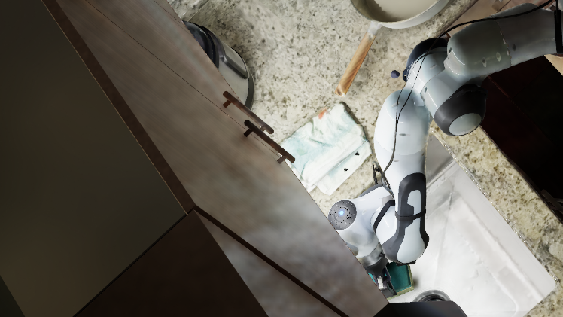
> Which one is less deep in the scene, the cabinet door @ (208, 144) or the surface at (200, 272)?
surface at (200, 272)
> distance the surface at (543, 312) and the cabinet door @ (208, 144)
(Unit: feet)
4
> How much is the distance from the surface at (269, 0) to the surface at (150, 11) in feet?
3
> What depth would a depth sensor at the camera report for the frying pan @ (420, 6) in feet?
17
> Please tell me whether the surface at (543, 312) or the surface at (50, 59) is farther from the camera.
surface at (543, 312)
